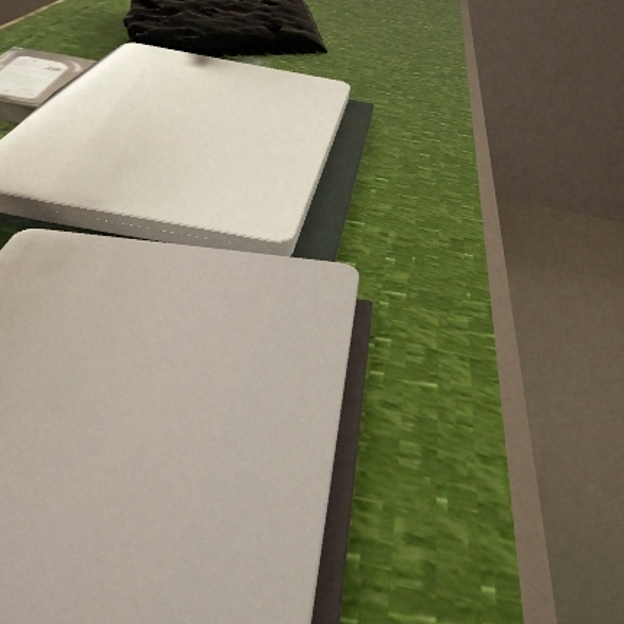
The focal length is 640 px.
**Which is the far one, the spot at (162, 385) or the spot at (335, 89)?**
the spot at (335, 89)

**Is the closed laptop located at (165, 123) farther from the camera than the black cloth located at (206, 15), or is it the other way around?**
the black cloth

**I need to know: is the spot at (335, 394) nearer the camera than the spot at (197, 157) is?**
yep

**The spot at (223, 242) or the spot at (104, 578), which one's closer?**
the spot at (104, 578)

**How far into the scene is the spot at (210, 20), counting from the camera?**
approximately 33.9 inches

